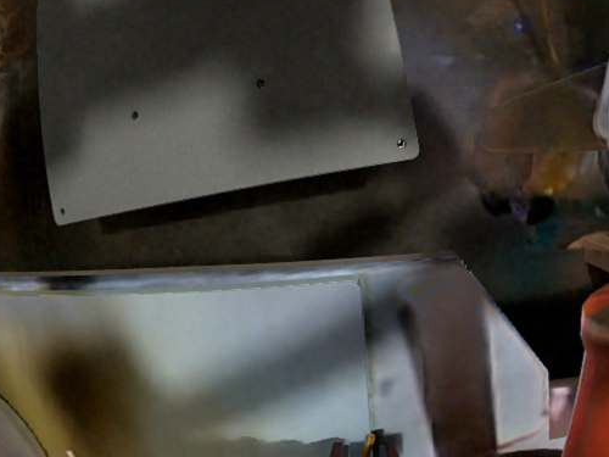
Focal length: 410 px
Q: I want to know how far the surface at (33, 393) is from the camera. Reply in plain English.
A: Around 20.6 cm.
Q: how much further is the surface at (395, 65) than the surface at (285, 424) from the cam
Reply in plain English.
A: About 29.6 cm further away.
Q: What's the depth to the surface at (93, 145)? Reply in plain English.
A: It's roughly 55.0 cm from the lens.
Q: Estimate the distance from the camera to the short skewer at pixel (367, 446). Reply in plain English.
A: It's 17.7 cm away.
